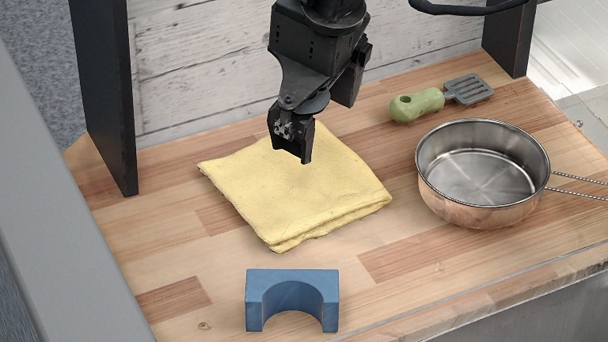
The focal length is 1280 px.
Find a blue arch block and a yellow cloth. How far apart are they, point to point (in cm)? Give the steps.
Blue arch block: pixel (320, 294), depth ≈ 83.1 cm
Yellow cloth: pixel (294, 190), depth ≈ 93.3 cm
Gap in the image plane ≈ 6.9 cm
Depth gap = 93.3 - 83.1 = 10.2 cm
Distance = √(gap in the image plane² + depth gap²) = √(6.9² + 10.2²) = 12.3 cm
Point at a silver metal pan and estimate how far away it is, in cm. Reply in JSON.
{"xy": [477, 160], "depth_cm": 97.1}
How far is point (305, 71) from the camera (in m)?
0.787
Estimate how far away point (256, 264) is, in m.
0.891
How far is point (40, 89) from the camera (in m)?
2.005
